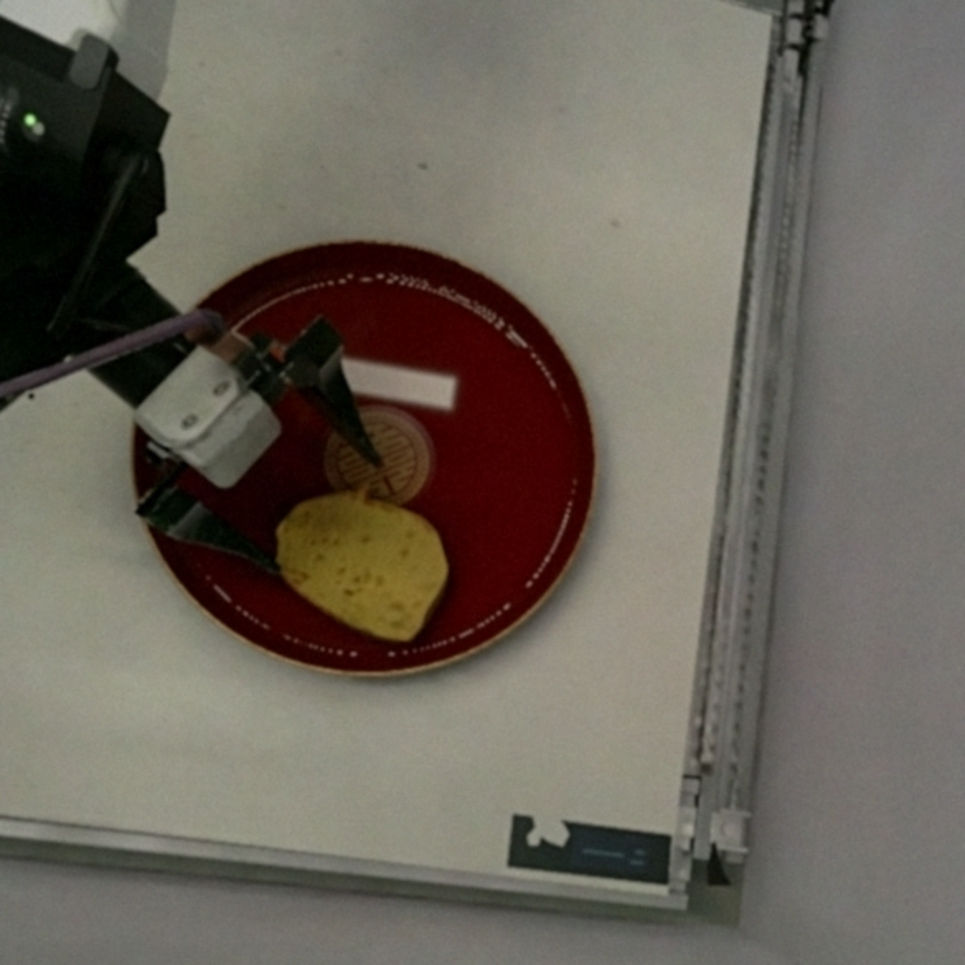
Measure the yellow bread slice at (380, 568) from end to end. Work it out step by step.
Real size ≈ 11.2 cm
Edges: (288, 514), (438, 603)
Size in the image = √((438 − 288)² + (603 − 514)²) = 174 px
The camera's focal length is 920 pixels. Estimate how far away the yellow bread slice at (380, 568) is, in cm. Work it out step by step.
Depth = focal length × real size ÷ size in the image = 920 × 11.2 ÷ 174 = 59.2 cm
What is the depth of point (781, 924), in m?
0.628
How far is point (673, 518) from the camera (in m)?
0.676
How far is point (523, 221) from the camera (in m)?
0.691
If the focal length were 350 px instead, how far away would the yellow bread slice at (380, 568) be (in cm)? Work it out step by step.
Depth = focal length × real size ÷ size in the image = 350 × 11.2 ÷ 174 = 22.5 cm
